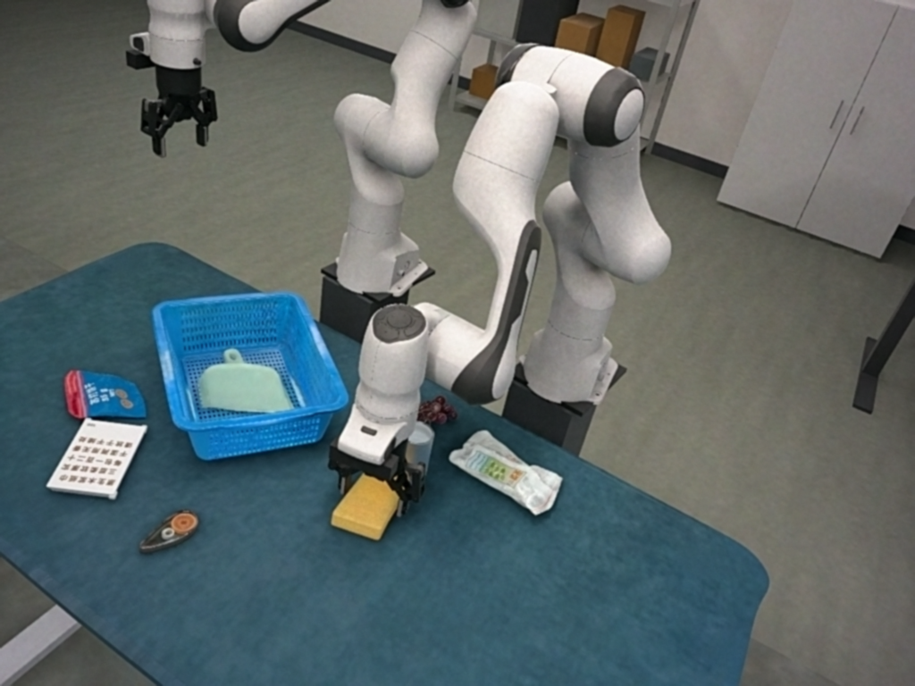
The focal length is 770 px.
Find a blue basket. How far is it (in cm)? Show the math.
Pixel: (310, 357)
Opposite edges: (165, 384), (330, 356)
Apparent size = √((330 - 165)² + (384 - 356)²) = 167 px
Actual size ≈ 26.5 cm
Depth = focal length × actual size / apparent size = 770 × 26.5 / 167 = 122.2 cm
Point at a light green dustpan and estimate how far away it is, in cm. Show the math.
Pixel: (253, 396)
Opposite edges: (199, 377), (282, 383)
Apparent size = √((282 - 199)² + (383 - 377)²) = 83 px
Actual size ≈ 14.1 cm
Depth = focal length × actual size / apparent size = 770 × 14.1 / 83 = 130.8 cm
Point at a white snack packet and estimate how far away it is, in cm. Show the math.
Pixel: (535, 489)
Opposite edges: (464, 443), (554, 500)
Apparent size = √((554 - 464)² + (500 - 443)²) = 107 px
Actual size ≈ 17.8 cm
Depth = focal length × actual size / apparent size = 770 × 17.8 / 107 = 128.1 cm
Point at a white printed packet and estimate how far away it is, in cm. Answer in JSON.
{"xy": [89, 472], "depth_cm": 113.0}
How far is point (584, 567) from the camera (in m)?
1.16
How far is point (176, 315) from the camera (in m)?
1.36
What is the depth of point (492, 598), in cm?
108.6
